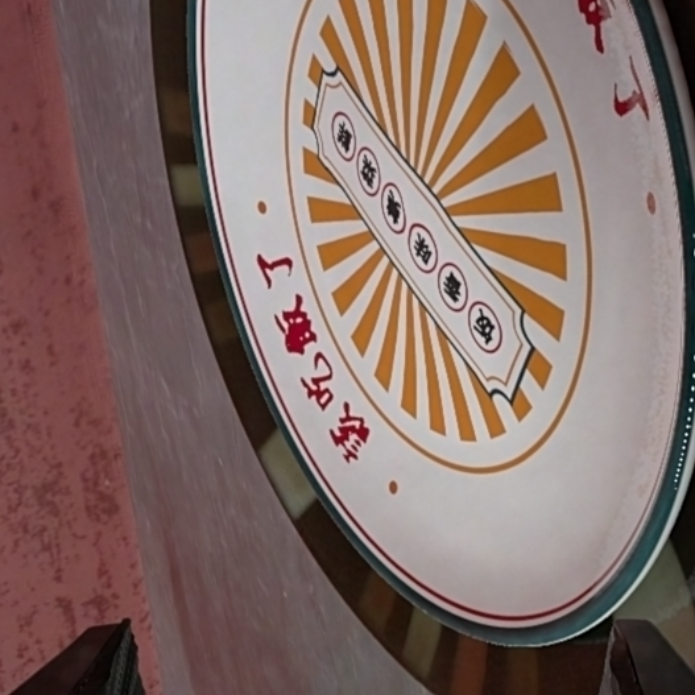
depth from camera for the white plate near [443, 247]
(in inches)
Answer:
That's 8.4 inches.
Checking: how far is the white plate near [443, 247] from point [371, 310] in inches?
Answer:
It comes to 1.6 inches.
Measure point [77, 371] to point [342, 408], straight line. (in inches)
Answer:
approx 13.4 inches
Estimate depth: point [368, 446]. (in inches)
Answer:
That's 10.3 inches.
